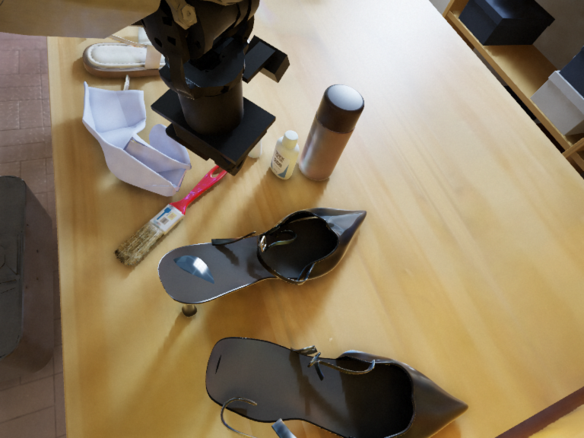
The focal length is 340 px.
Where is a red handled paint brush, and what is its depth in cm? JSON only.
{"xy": [164, 218], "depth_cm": 38.2}
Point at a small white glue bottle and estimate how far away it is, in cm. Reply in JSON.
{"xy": [282, 160], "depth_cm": 42.6}
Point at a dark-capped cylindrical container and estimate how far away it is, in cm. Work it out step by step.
Pixel: (328, 150)
Endpoints: (305, 141), (340, 156)
Span in pixels = sqrt((340 - 305)**2 + (156 - 141)**2) = 38 px
Physical span ~ 4.8 cm
Distance from the camera = focal length * physical span / span in pixels = 340 * 4.8 / 38 = 42.9 cm
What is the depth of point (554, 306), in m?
0.447
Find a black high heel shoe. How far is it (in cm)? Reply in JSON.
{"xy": [256, 366], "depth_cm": 26.0}
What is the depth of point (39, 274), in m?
0.913
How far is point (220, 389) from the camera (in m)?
0.241
